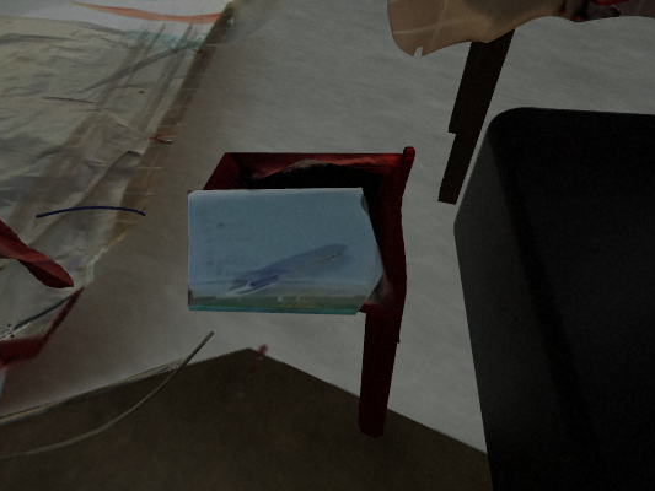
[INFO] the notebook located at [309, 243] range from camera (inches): 19.3
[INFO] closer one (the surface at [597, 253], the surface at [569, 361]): surface at [569, 361]
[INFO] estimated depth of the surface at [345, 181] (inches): 22.5
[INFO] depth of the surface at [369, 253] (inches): 19.0
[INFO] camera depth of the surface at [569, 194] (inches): 21.5
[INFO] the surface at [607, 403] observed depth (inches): 14.9
